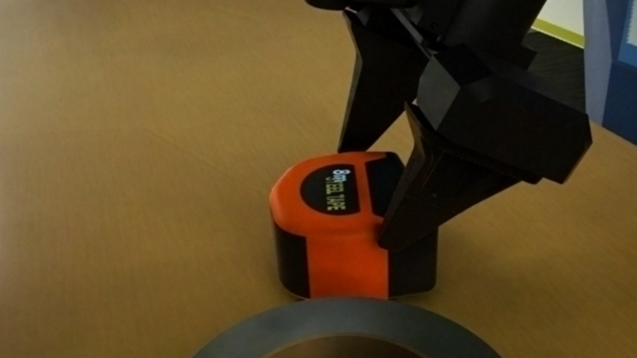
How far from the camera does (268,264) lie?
413 mm

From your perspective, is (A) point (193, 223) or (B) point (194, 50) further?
(B) point (194, 50)

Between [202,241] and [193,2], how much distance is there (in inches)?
17.82

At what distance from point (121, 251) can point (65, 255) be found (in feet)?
0.099

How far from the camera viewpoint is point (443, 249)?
16.45 inches

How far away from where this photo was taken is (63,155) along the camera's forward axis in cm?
53.4

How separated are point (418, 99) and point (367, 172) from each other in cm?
10.3

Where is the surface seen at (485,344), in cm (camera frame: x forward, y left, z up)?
(28.0, -6.0, -6.0)

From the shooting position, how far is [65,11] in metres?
0.817

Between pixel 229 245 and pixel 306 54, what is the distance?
0.949 feet

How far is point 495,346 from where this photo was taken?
13.80 inches

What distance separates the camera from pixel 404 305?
301 millimetres

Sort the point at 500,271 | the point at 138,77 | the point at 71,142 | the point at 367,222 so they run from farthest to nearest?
the point at 138,77 → the point at 71,142 → the point at 500,271 → the point at 367,222

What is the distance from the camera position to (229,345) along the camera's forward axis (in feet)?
0.940

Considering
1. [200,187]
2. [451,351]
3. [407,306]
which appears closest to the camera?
[451,351]

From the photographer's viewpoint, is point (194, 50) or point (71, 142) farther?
point (194, 50)

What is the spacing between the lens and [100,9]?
0.816 meters

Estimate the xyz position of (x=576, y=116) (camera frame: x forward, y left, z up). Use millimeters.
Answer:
(288, -95, 23)

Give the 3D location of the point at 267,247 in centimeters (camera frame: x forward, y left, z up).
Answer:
(42.7, 2.8, -3.8)

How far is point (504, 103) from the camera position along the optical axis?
27.5 cm

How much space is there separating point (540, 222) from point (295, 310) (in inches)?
7.52

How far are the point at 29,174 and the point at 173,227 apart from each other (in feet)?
0.418

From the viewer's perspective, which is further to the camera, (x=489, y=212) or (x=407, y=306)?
(x=489, y=212)
